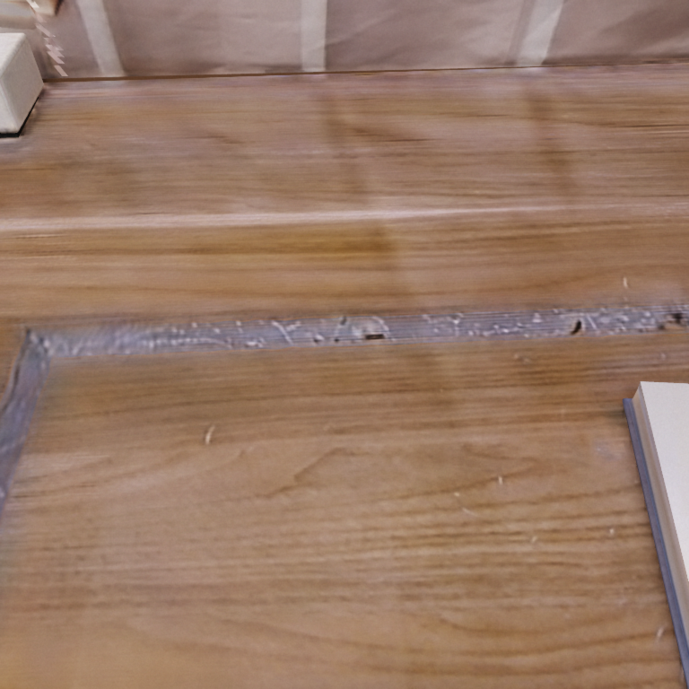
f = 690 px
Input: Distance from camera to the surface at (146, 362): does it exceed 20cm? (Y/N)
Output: Y.
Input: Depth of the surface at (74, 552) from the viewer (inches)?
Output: It's roughly 12.1in from the lens.
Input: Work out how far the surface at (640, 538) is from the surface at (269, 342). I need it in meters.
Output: About 0.207m apart.
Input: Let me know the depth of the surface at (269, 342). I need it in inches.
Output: I'd estimate 15.1in.
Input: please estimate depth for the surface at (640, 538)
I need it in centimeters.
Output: It's about 30.8cm away.
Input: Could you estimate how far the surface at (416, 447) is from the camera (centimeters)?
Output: Around 33.9cm.
